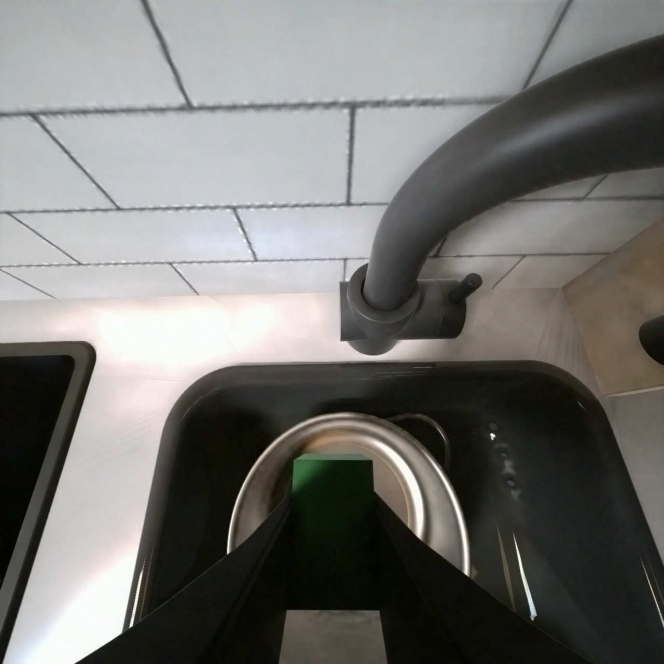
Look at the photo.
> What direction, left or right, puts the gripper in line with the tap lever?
right
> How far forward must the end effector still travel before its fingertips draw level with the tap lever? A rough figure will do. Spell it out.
six centimetres
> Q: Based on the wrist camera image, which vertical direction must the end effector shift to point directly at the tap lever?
up
